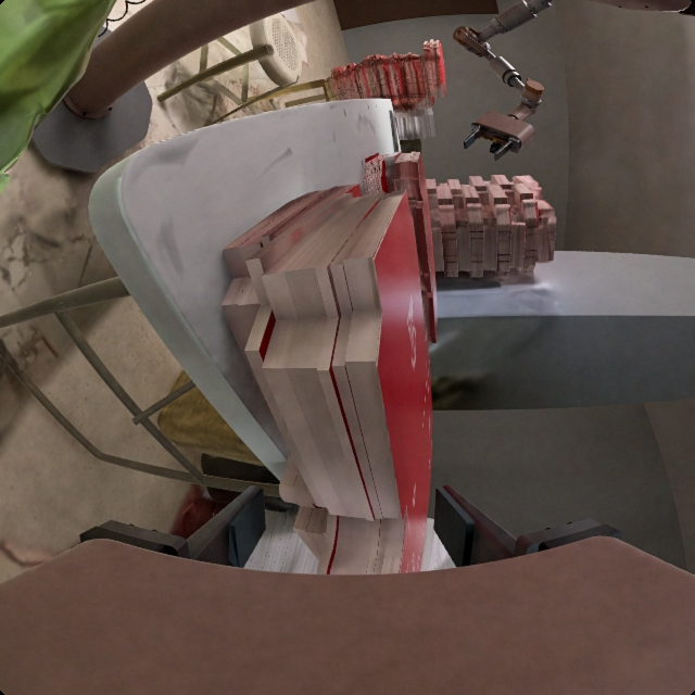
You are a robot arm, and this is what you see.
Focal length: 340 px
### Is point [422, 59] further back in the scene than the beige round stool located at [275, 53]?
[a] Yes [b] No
a

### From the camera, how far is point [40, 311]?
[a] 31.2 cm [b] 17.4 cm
a

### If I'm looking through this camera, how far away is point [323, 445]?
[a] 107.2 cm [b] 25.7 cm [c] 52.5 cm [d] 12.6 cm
d

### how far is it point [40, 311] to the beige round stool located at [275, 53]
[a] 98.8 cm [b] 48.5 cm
a

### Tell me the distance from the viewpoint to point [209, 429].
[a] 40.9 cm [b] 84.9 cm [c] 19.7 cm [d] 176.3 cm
b

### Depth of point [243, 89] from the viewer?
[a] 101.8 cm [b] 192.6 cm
a

